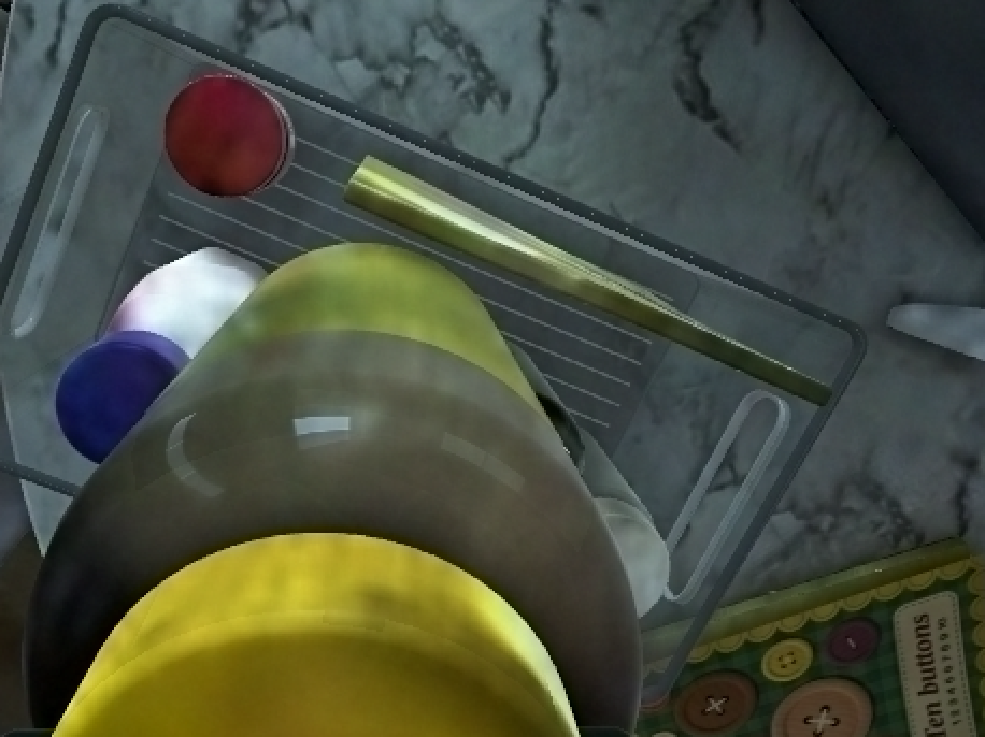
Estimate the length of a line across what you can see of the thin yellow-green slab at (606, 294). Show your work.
Actual span ≈ 14.2 cm
Opposite edges: (352, 177), (830, 397)
Span in pixels = √((830 - 352)² + (397 - 177)²) = 526 px
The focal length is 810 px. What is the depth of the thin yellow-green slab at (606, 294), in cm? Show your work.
Depth = focal length × actual span / span in pixels = 810 × 14.2 / 526 = 21.9 cm
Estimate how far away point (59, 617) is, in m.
0.093
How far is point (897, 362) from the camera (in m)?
0.383
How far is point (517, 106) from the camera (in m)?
0.355
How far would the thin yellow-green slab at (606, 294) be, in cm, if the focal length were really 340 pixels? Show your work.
Depth = focal length × actual span / span in pixels = 340 × 14.2 / 526 = 9.2 cm
